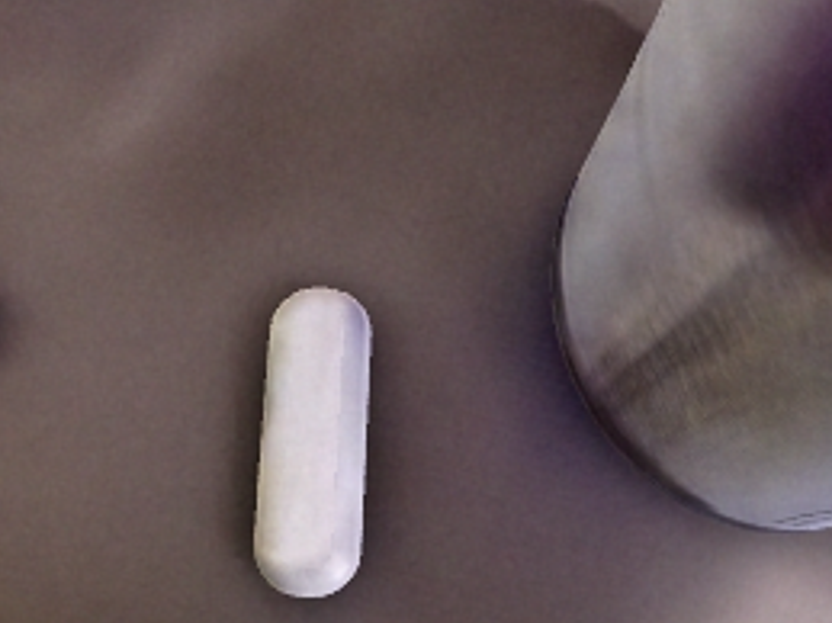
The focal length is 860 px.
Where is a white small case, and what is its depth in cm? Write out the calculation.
Location: (303, 451)
Edge pixels: (305, 596), (319, 289)
Apparent size = √((319 - 305)² + (596 - 289)²) = 307 px
True size ≈ 6.7 cm
Depth = focal length × true size / apparent size = 860 × 6.7 / 307 = 18.8 cm
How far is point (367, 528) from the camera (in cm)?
19.0
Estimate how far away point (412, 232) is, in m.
0.216
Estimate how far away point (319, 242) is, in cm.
21.5
